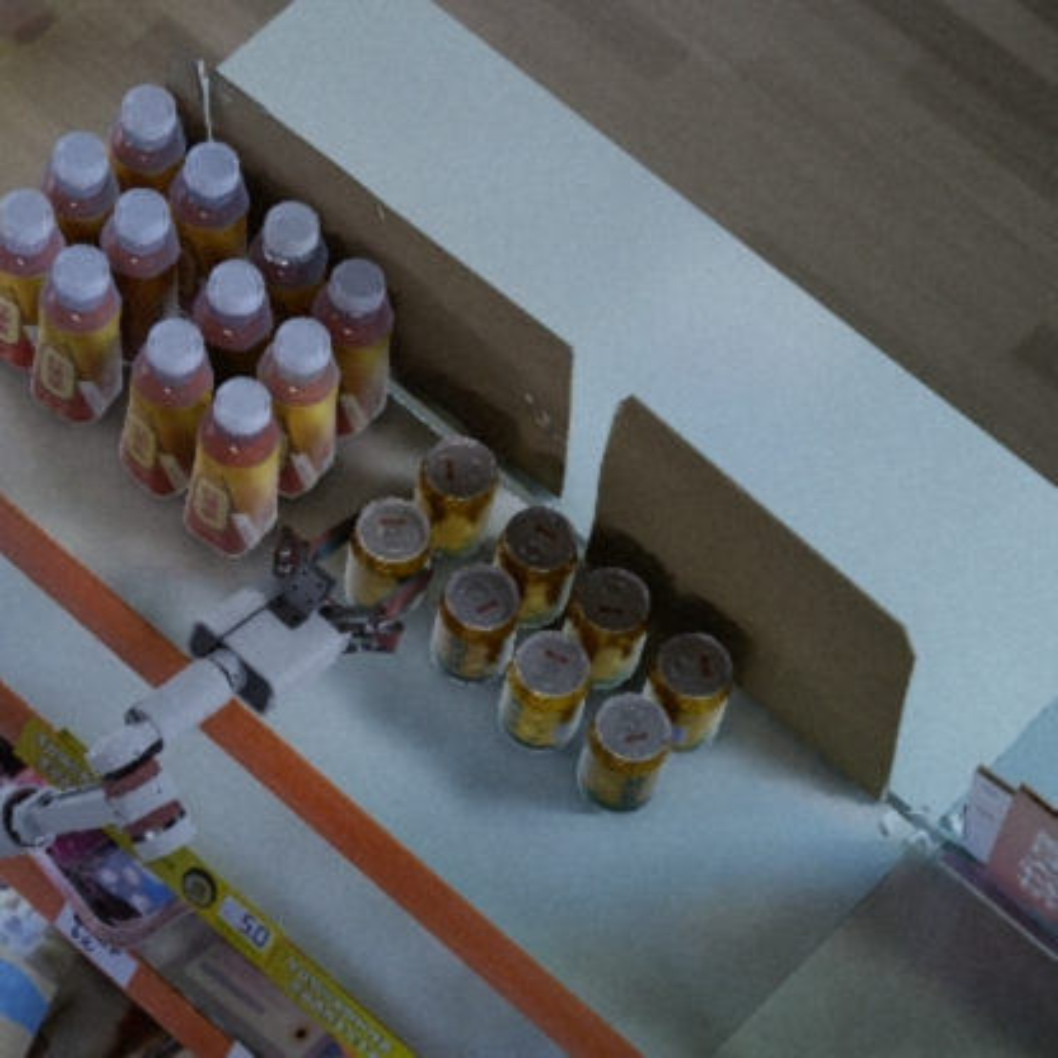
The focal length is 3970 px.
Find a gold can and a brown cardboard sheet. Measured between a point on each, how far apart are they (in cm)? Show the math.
Gold can: at (693, 667), depth ≈ 307.4 cm
Brown cardboard sheet: at (642, 520), depth ≈ 311.1 cm
Difference in the image plane ≈ 11.9 cm
Depth difference = 311.1 - 307.4 = 3.7 cm
Straight-line distance = √(difference in the image plane² + depth difference²) = √(11.9² + 3.7²) = 12.5 cm
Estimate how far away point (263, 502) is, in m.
3.156
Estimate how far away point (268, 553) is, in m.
3.208
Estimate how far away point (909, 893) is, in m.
3.082
